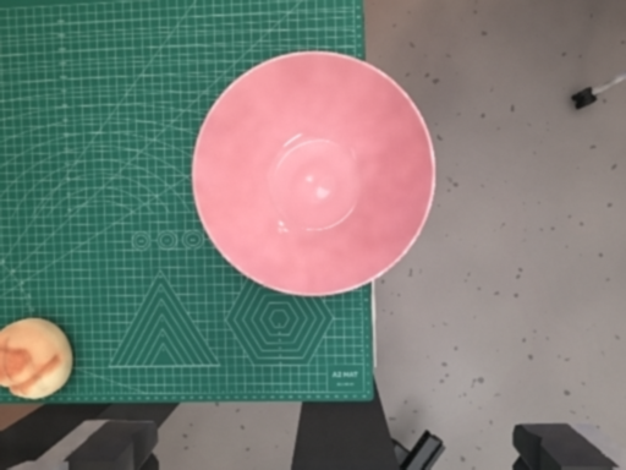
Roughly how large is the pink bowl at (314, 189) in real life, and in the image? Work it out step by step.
Actual span ≈ 20.6 cm
Edges: (313, 51), (313, 295)
Apparent span = 295 - 51 = 244 px
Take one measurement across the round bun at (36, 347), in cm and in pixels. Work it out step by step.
Actual span ≈ 8.1 cm
Edges: (36, 318), (36, 397)
Apparent span = 397 - 318 = 79 px
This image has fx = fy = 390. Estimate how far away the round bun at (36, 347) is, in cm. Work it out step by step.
Distance from the camera = focal length × actual span / apparent span = 390 × 8.1 / 79 = 40.0 cm
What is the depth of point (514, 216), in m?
1.161
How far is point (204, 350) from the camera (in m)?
0.426
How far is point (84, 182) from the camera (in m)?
0.428
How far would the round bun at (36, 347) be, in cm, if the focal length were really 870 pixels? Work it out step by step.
Distance from the camera = focal length × actual span / apparent span = 870 × 8.1 / 79 = 89.2 cm
